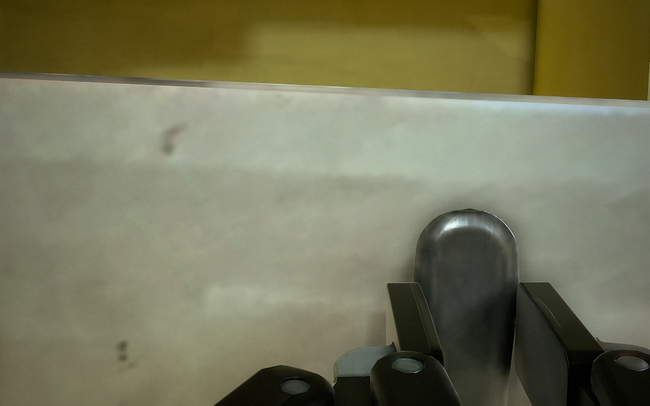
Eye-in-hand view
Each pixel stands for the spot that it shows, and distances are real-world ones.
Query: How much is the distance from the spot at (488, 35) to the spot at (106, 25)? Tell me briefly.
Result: ~0.209 m
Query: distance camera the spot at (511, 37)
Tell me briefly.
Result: About 0.405 m.
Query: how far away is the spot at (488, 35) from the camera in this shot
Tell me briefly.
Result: Its depth is about 0.405 m.
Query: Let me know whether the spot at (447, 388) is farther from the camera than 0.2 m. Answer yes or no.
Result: No
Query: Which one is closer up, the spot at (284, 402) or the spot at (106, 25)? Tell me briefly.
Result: The spot at (284, 402) is closer.
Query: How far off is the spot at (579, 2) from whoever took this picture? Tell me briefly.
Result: Depth: 0.330 m.
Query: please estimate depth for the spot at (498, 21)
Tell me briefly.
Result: The depth is 0.405 m.
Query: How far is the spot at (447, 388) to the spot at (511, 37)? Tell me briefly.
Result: About 0.326 m, straight-line.
